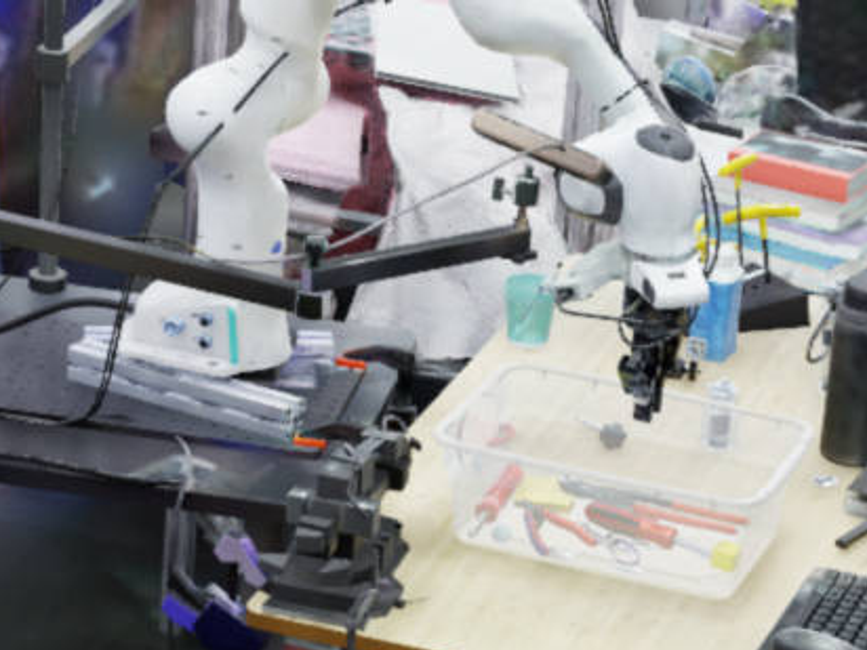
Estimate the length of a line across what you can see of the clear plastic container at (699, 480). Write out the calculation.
True span ≈ 41.5 cm
Edge pixels: (431, 436), (780, 514)
Apparent span = √((780 − 431)² + (514 − 436)²) = 358 px
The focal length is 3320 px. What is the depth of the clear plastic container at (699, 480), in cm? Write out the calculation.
Depth = focal length × true span ÷ apparent span = 3320 × 41.5 ÷ 358 = 384.9 cm
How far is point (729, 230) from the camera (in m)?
4.777
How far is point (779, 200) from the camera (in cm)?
477.1
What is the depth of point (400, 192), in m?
4.902
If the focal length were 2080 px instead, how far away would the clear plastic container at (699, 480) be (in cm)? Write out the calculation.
Depth = focal length × true span ÷ apparent span = 2080 × 41.5 ÷ 358 = 241.1 cm
